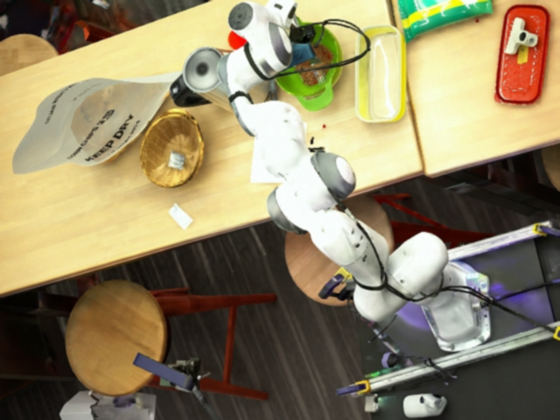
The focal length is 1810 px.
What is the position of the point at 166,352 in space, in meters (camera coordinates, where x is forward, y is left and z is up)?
(5.074, 0.318, -0.399)

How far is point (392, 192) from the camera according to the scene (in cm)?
546.2

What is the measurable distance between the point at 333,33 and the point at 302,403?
4.708 feet

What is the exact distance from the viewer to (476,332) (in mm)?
4414

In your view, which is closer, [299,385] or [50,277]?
[50,277]

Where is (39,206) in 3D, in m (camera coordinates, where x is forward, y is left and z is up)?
(4.877, 0.648, 0.011)

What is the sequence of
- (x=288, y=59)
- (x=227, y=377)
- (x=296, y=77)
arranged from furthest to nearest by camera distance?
(x=227, y=377)
(x=296, y=77)
(x=288, y=59)

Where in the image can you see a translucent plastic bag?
(87, 136)

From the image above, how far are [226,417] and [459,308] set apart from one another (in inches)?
57.45

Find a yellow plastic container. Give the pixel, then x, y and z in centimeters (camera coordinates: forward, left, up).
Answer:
(377, 77), at (446.3, -24.1, 32.7)

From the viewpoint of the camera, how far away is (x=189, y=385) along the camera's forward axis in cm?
421.2

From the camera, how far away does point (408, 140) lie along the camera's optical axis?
441.0cm

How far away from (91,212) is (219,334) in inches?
39.79

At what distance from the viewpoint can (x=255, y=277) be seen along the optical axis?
5.643 m

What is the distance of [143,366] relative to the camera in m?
4.274

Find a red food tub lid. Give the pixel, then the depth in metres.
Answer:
(514, 85), 4.287 metres

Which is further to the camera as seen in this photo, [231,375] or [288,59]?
[231,375]

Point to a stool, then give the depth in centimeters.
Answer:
(93,336), 511.3 centimeters

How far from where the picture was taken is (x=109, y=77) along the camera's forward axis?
15.817 ft

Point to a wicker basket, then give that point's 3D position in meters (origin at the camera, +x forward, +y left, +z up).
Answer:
(178,130), at (4.660, 0.261, 0.204)

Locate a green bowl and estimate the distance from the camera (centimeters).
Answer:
(294, 80), 454.0 centimeters

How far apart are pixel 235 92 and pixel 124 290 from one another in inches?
42.60

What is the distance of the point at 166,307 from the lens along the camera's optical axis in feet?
16.722
